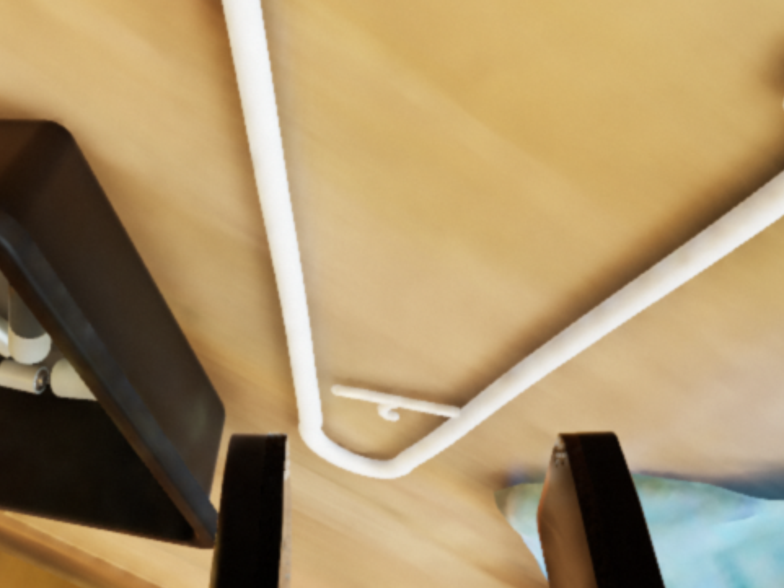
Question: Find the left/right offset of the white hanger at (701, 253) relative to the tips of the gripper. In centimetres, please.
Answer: right: 7 cm

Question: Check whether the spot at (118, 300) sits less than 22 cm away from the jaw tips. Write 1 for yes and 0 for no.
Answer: 1

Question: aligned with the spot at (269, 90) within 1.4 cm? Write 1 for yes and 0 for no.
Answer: 0

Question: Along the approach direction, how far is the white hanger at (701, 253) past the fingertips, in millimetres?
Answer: 85 mm

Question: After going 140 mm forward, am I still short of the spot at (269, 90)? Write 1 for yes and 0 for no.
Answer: 0

